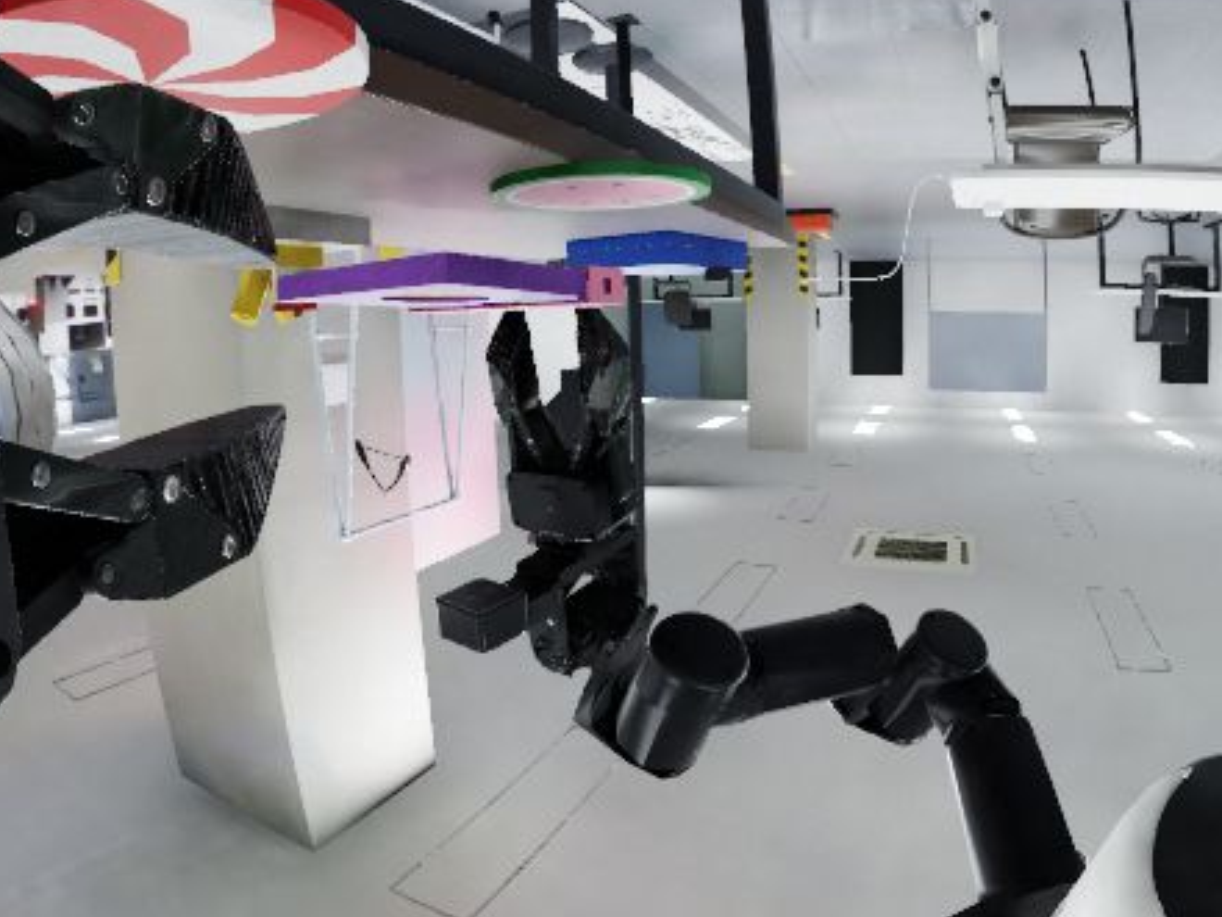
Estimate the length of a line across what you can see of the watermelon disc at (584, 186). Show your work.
True size: about 12.7 cm
Opposite edges: (489, 186), (710, 186)
Size in the image = 710 - 489 = 221 px
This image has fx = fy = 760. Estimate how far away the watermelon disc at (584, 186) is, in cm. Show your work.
Depth = focal length * true size / size in the image = 760 * 12.7 / 221 = 43.7 cm
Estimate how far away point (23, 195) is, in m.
0.09
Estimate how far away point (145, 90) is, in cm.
11.3
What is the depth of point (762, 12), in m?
0.80
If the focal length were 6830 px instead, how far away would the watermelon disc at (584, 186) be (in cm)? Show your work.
Depth = focal length * true size / size in the image = 6830 * 12.7 / 221 = 392.5 cm
